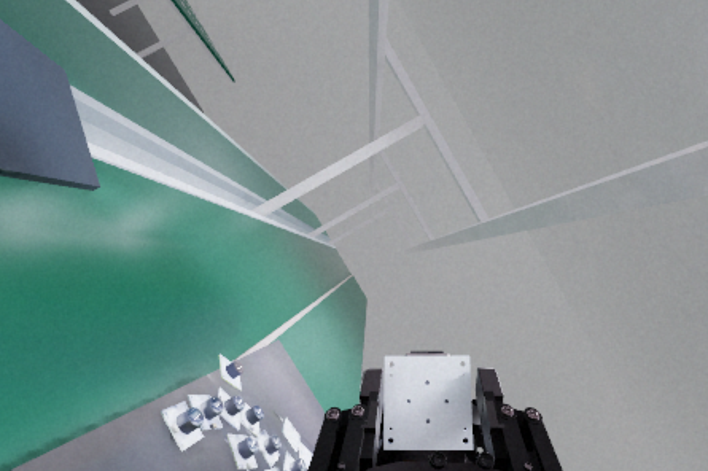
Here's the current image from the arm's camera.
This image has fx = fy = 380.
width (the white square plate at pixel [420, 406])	4 cm
